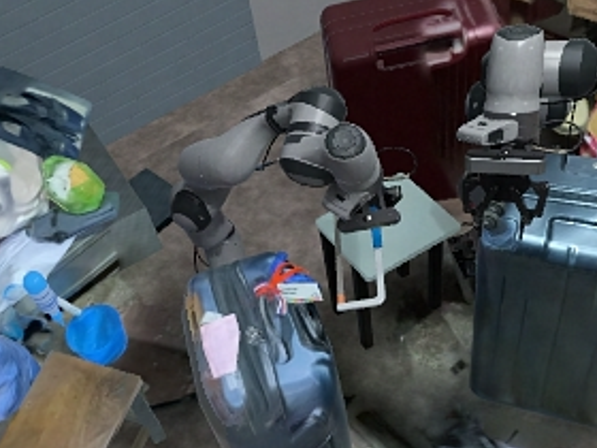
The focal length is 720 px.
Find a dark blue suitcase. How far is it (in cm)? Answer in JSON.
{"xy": [297, 442], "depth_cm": 145.3}
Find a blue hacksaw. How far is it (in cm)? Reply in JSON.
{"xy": [376, 231], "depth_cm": 153.6}
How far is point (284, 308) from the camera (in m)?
1.49
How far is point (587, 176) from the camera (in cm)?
143.4
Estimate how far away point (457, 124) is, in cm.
203.5
